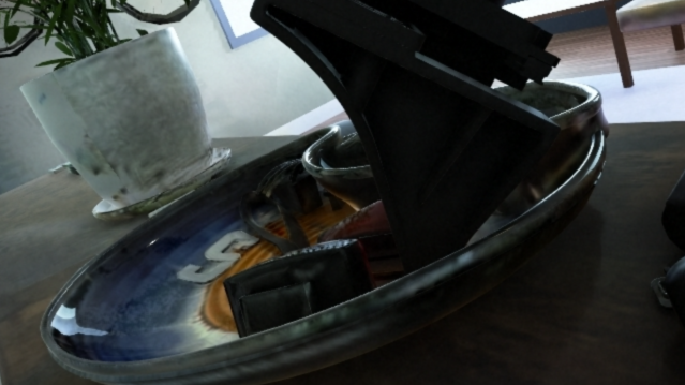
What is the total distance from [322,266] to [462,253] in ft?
0.18

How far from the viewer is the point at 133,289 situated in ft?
1.14

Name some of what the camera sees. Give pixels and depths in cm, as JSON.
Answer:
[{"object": "potted plant", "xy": [152, 134], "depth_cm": 62.7}]

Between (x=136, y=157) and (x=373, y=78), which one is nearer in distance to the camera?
(x=373, y=78)

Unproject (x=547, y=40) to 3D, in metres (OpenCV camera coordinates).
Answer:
(0.067, -0.050, 0.199)

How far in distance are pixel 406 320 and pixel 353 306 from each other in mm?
21

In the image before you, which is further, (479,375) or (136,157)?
(136,157)

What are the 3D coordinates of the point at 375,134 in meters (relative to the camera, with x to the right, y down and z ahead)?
(0.011, -0.020, 0.206)

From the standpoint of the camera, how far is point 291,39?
0.18 m

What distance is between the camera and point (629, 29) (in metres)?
0.68

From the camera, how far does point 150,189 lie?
64.8 cm

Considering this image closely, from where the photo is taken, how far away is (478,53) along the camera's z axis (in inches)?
8.77

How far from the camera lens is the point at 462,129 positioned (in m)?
0.20

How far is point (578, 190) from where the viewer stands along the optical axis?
0.21m

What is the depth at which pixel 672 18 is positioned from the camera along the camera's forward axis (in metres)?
0.64

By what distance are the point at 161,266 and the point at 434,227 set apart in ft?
0.69

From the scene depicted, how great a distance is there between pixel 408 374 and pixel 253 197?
22.7 cm

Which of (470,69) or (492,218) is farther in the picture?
(492,218)
